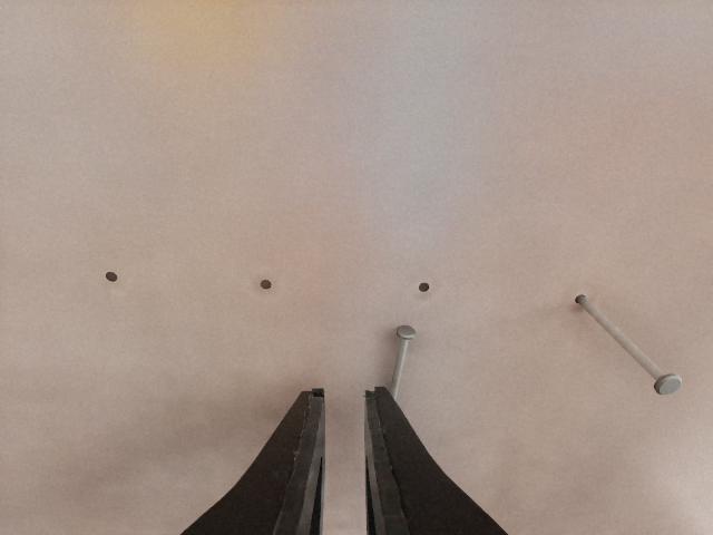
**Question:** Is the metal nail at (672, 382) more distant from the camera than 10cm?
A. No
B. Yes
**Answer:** A

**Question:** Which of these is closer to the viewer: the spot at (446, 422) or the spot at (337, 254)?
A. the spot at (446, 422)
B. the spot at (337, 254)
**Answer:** B

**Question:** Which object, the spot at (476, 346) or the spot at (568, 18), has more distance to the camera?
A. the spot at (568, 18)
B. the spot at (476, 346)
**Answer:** B

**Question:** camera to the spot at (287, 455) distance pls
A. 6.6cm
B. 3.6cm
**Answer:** A

